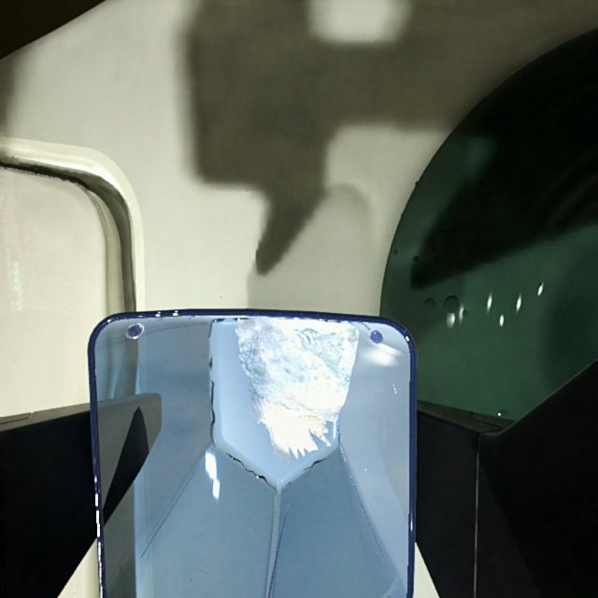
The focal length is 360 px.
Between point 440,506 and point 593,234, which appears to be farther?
point 593,234

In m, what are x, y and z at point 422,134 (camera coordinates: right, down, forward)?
(0.051, -0.068, 0.148)

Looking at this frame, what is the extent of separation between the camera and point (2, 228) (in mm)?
213

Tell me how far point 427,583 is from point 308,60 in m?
0.242

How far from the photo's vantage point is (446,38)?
0.144 m

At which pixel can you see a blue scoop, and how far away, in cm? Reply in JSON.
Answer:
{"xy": [268, 462], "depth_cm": 14.2}

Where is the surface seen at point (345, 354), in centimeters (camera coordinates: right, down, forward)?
(1.5, 1.7, 11.3)

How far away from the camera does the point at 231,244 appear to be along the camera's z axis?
154mm

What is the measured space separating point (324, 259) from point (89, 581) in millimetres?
210

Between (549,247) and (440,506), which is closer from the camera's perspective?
(440,506)

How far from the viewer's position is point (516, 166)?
14.0 cm

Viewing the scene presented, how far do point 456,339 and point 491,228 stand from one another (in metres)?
0.046

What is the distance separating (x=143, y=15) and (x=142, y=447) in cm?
16.4

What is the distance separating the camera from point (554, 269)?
0.456ft

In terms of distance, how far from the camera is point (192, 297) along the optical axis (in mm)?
158

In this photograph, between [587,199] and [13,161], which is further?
[13,161]

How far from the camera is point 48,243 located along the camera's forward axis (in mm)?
189

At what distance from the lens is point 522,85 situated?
14.1cm
